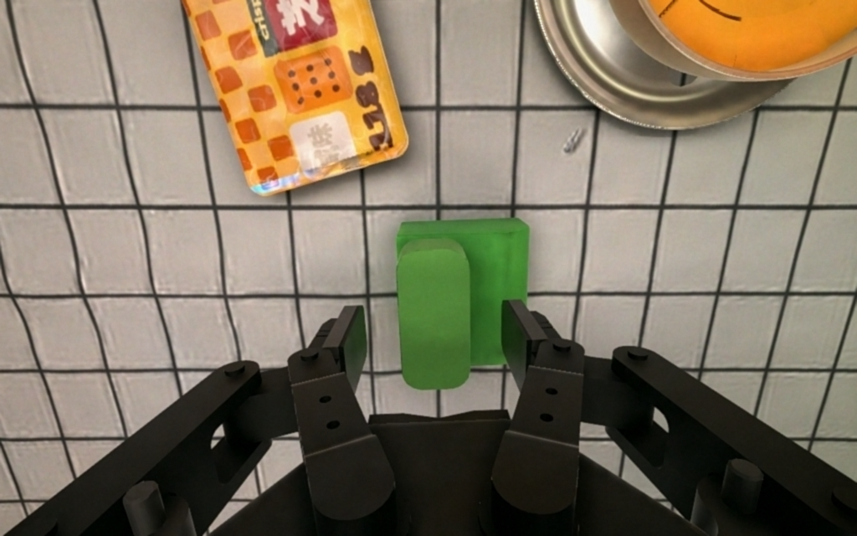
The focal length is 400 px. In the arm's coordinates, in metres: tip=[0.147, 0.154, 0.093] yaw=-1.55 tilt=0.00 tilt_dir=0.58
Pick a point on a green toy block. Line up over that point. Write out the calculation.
Green toy block: pixel (453, 320)
Spot straight below the gripper: (433, 322)
Error right in the image ≈ 0.008 m
Error up in the image ≈ 0.001 m
Image right, in the arm's axes = (cos(yaw), sin(yaw)) = (cos(-1.55), sin(-1.55)) = (0.021, -1.000)
Image up, in the arm's axes = (-sin(yaw), cos(yaw)) = (1.000, 0.021)
Move = error right × image right + error up × image up = 0.008 × (0.021, -1.000) + 0.001 × (1.000, 0.021) = (0.001, -0.008) m
New position = tip + move = (0.147, 0.154) + (0.001, -0.008) = (0.148, 0.146) m
Length of the move = √(0.001² + (-0.008)²) = 0.008 m
Lined up already (within 0.02 m)? 0.008 < 0.02, so yes
